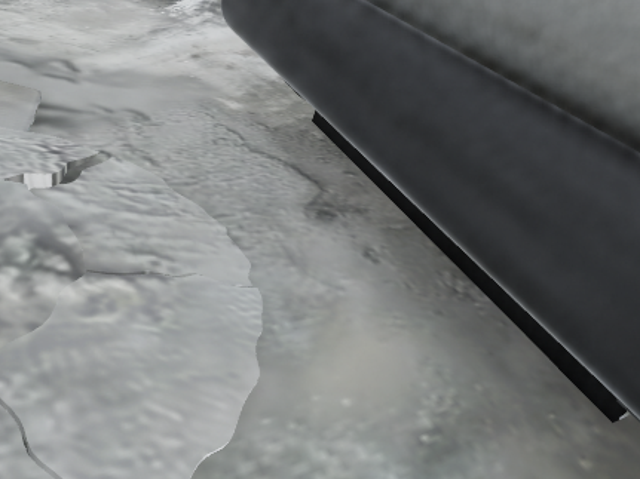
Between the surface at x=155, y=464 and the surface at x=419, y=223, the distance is 9.2 inches.
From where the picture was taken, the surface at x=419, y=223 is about 12.8 inches away.
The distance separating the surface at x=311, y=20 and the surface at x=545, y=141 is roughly 6.6 inches.
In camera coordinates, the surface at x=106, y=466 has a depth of 5.4 inches.
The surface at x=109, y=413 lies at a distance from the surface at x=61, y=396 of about 0.6 inches.
